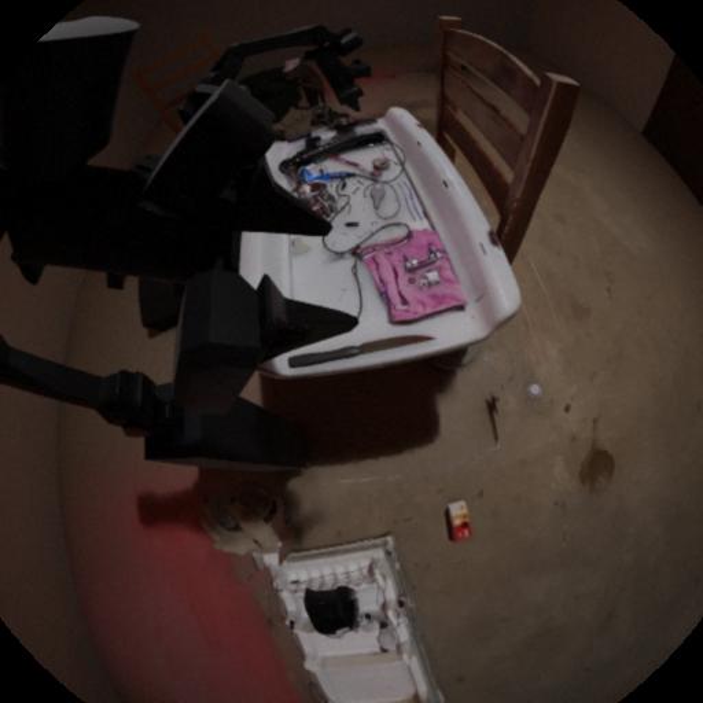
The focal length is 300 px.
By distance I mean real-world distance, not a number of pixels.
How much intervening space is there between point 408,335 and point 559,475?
2.749 feet

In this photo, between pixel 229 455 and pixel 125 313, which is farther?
pixel 125 313

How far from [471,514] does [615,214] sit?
1.604m

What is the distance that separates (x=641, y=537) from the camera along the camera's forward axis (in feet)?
2.011

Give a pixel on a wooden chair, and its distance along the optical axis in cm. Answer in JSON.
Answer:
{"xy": [511, 206], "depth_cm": 37.0}

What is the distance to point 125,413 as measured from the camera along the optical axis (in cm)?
31.4

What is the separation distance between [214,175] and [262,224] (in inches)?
4.38

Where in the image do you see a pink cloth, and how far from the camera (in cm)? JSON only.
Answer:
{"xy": [383, 272], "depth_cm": 47.3}

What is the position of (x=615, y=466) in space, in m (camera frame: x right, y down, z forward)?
(0.948, 0.411, 0.743)

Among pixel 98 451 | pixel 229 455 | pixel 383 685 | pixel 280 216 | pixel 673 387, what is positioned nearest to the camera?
pixel 280 216

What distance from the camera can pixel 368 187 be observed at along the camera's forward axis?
58.7 cm

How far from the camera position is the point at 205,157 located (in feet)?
0.296

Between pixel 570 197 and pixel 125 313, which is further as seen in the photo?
pixel 125 313

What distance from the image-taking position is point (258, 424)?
2.191 ft

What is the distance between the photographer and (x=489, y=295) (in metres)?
0.396

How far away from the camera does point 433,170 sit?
0.493 m

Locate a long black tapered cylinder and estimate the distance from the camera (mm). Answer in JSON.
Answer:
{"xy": [301, 162], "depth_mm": 626}

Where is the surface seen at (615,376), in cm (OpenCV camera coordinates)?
(100.0, 9.6, 84.1)

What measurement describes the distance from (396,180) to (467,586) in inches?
46.19

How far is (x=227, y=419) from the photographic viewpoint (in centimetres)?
53.4
